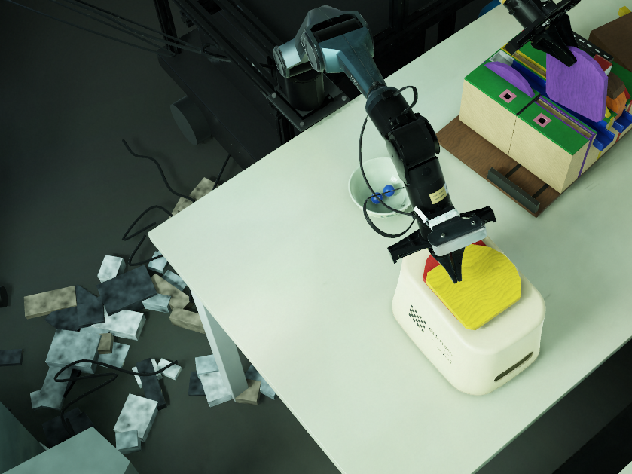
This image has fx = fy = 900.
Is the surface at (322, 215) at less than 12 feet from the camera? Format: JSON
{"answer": true}
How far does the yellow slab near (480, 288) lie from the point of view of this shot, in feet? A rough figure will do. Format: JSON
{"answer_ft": 5}
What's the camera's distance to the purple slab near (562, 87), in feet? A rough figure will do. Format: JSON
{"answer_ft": 5}
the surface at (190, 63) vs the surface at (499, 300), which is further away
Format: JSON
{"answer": "surface at (190, 63)"}
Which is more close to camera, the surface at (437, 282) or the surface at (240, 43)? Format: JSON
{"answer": "surface at (437, 282)"}
